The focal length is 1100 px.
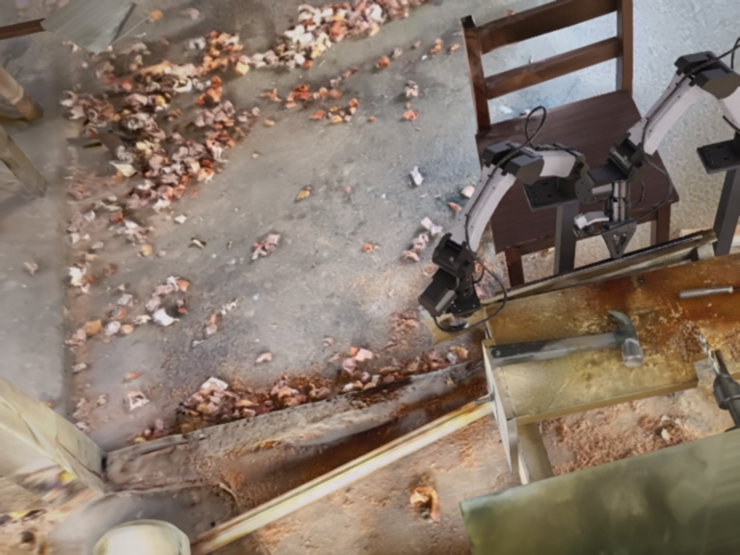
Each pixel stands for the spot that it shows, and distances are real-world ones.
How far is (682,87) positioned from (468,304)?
25.68 inches

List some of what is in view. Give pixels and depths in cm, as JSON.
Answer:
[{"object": "thin light wooden strip", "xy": [420, 437], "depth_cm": 322.0}]

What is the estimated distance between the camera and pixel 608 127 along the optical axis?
320.3cm

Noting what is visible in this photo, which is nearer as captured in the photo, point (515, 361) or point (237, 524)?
point (515, 361)

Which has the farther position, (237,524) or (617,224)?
(237,524)

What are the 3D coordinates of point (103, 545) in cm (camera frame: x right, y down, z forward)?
(-68.3, 68.8, 283.0)

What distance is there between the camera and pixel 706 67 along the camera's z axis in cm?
236.7

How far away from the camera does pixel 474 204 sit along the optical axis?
90.22 inches

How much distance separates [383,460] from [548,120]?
3.640ft

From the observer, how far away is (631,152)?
240.8 centimetres

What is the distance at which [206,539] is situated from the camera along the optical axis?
3127 millimetres

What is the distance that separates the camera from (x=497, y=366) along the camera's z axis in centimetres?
241.9

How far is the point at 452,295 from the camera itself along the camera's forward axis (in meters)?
2.366

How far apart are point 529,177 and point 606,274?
14.05 inches

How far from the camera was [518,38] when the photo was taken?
3.064m

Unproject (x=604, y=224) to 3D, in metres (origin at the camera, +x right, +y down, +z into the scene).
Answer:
(0.537, -0.120, 2.523)

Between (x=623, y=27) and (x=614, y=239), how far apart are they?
2.739 feet
